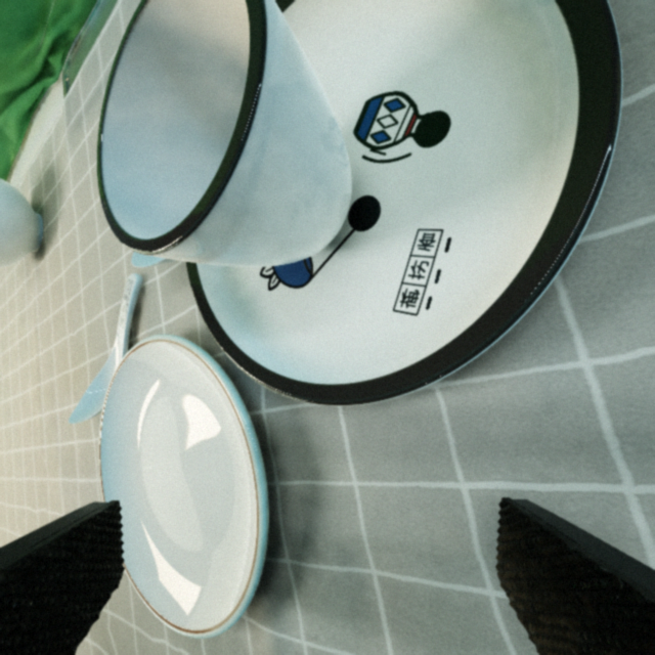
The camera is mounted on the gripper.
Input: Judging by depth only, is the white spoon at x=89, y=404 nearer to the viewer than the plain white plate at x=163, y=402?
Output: no
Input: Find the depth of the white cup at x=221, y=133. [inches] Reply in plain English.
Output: Looks like 4.7 inches.
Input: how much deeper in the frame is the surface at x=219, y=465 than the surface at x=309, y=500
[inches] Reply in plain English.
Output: Approximately 1.1 inches.
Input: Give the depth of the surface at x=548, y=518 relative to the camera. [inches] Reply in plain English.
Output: Roughly 2.4 inches.
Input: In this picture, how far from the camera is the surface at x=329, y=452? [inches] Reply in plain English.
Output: I'd say 5.7 inches.
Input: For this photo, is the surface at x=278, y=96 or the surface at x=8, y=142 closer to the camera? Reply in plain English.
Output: Should be the surface at x=278, y=96.
